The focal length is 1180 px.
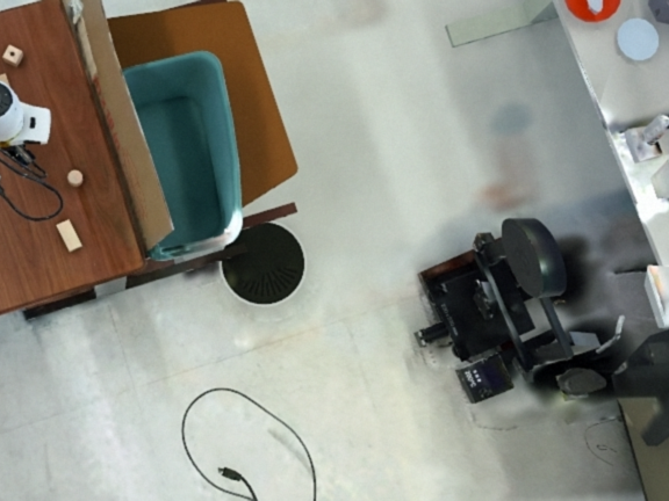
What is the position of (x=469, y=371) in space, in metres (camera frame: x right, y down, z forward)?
(0.367, 0.329, 3.202)

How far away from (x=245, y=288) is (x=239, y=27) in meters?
0.804

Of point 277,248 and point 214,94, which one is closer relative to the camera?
point 214,94

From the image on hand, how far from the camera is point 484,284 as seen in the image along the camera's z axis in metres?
3.043

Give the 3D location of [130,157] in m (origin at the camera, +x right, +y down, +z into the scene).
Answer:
(-0.413, -0.189, 2.375)

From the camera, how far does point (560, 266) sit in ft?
8.637

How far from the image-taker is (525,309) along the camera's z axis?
3220mm

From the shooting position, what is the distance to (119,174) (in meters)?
2.469

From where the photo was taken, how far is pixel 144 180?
2.337 metres

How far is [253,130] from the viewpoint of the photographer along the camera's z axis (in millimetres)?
2621

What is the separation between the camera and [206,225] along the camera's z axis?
2.571 m

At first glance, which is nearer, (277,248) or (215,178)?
(215,178)

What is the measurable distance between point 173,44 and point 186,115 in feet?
0.543

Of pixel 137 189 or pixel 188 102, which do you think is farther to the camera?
pixel 188 102

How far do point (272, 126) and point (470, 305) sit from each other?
0.868 metres

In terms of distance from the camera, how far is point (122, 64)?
2.588 m

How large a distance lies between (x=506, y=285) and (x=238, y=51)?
1050 mm
